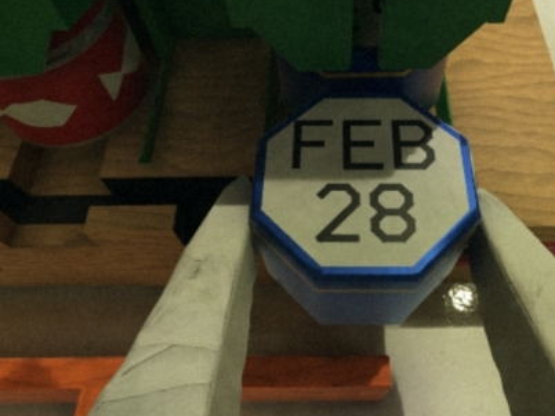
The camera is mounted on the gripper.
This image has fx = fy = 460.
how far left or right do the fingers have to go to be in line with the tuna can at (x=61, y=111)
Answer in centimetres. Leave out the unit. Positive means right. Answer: -9.4
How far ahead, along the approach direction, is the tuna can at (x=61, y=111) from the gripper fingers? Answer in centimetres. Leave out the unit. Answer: 3.2
